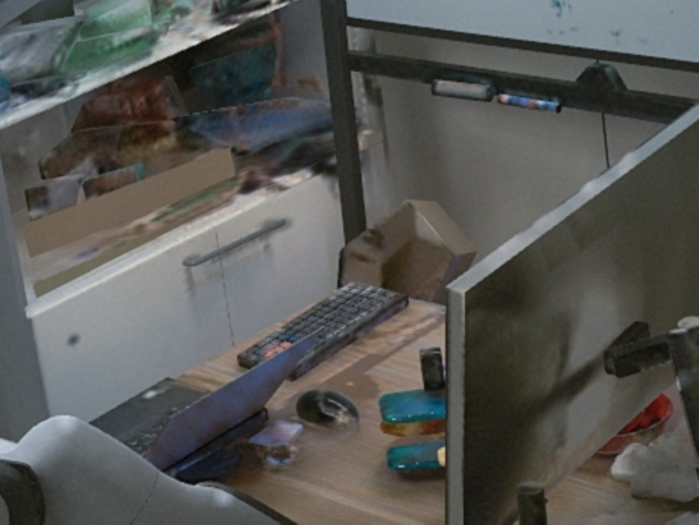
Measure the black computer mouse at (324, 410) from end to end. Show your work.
True span ~ 9.4 cm
Endpoints: (296, 410), (358, 410)
Span in pixels = 358 - 296 = 62 px
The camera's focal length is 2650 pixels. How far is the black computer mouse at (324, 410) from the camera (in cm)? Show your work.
Distance = focal length * true span / span in pixels = 2650 * 9.4 / 62 = 401.8 cm
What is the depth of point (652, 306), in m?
3.349
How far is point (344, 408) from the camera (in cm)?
377.2
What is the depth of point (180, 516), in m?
2.365
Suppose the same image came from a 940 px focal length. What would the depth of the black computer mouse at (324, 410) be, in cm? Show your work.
Distance = focal length * true span / span in pixels = 940 * 9.4 / 62 = 142.5 cm
